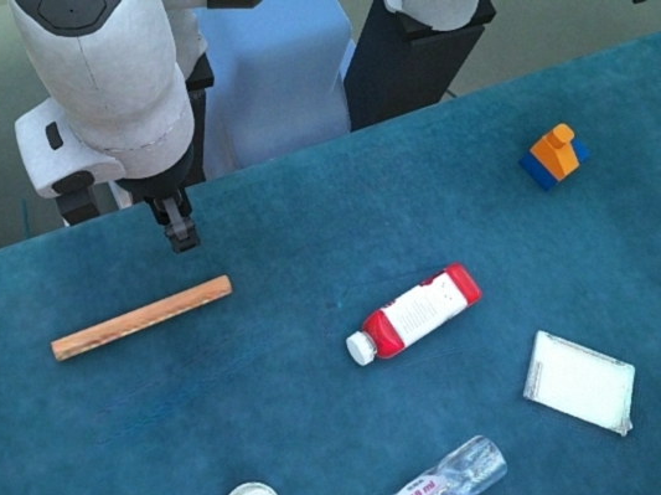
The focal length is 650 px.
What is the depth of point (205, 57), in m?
1.008
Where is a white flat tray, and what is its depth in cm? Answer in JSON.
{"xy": [597, 401], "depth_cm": 89.6}
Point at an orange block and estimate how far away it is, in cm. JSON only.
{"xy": [562, 154], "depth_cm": 95.8}
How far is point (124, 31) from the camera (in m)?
0.355
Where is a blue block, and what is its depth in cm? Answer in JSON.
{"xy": [540, 176], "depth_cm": 100.6}
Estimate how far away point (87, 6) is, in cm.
34.2
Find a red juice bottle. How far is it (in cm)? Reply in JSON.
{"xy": [383, 336], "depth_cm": 84.3}
